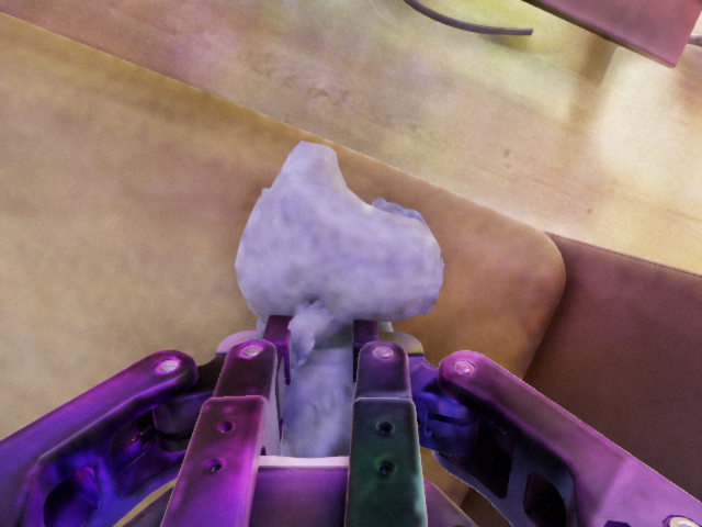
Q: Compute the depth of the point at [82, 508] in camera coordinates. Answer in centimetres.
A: Roughly 9.5 cm from the viewpoint.
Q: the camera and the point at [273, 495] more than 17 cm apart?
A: no
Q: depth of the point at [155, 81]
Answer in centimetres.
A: Looks like 18.3 cm.
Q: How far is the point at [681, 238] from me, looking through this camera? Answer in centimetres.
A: Its depth is about 69.8 cm.
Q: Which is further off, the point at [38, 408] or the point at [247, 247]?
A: I'd go with the point at [38, 408].
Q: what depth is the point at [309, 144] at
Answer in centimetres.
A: Approximately 12.6 cm.
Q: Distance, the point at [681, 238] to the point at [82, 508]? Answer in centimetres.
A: Around 81.9 cm, point to point.
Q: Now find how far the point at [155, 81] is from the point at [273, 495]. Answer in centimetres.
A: I get 16.5 cm.
